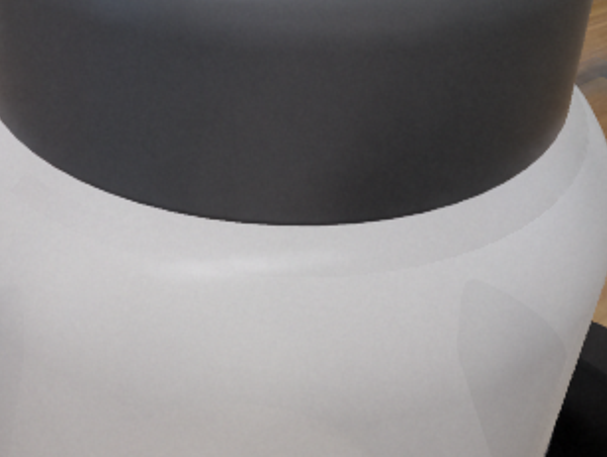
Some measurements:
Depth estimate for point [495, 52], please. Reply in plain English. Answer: Depth: 2.1 in.
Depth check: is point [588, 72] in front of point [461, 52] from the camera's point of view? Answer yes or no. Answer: No
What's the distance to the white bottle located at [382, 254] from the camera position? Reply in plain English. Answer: 2.3 in from the camera.
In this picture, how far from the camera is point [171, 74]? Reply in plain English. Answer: Its depth is about 2.0 in.
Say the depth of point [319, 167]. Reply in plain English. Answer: About 2.1 in.
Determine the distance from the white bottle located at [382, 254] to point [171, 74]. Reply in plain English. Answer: About 0.7 in, straight-line.
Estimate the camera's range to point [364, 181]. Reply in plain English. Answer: It's roughly 2.1 in from the lens.
